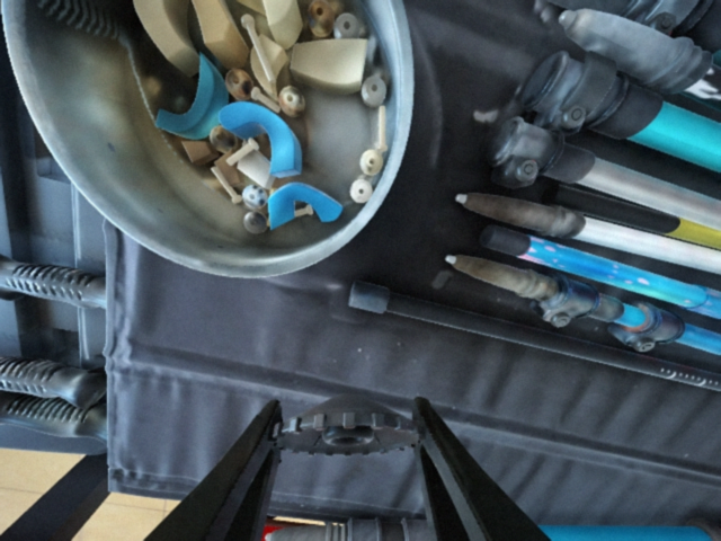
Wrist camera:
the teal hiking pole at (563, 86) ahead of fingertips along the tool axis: 7.4cm
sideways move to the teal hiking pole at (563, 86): right: 10.7cm
